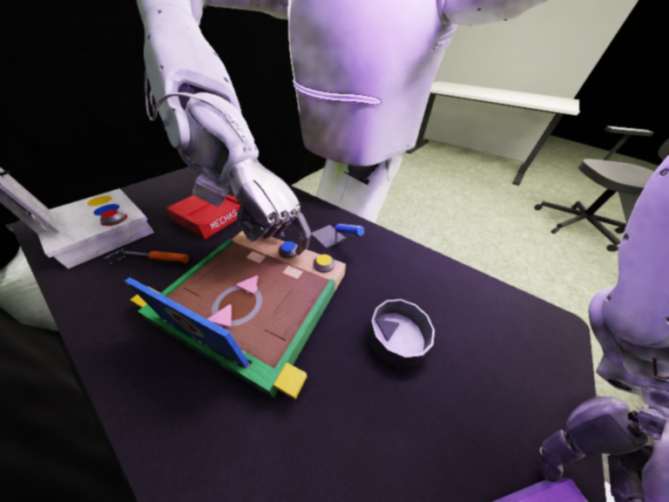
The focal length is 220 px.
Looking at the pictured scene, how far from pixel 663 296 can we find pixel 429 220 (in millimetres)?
1847

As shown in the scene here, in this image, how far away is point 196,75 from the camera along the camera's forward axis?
1.050ft

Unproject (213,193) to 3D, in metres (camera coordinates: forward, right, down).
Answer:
(0.365, -0.199, -0.094)

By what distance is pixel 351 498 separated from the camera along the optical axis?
249 millimetres

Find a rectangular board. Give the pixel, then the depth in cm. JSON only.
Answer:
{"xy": [287, 317], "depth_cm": 36.7}

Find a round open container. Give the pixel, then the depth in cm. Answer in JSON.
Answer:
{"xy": [410, 348], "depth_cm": 36.7}

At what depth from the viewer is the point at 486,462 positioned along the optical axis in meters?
0.275

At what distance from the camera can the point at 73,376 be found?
38.28 inches

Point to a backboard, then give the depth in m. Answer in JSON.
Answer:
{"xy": [215, 335], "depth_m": 0.258}

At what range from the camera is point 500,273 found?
1.506m

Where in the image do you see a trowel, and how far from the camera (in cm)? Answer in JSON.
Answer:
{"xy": [327, 235], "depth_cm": 57.0}

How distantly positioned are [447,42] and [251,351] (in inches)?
27.39

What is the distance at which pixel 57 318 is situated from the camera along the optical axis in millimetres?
387

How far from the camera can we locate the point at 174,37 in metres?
0.313

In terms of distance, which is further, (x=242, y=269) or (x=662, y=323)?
(x=242, y=269)

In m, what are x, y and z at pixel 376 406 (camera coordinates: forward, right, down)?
(0.312, 0.060, 0.219)

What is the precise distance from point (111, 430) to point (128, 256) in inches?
13.88

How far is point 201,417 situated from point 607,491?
753mm

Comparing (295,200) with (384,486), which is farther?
(295,200)

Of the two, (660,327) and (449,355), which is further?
(449,355)

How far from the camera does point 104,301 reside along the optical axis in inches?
16.34
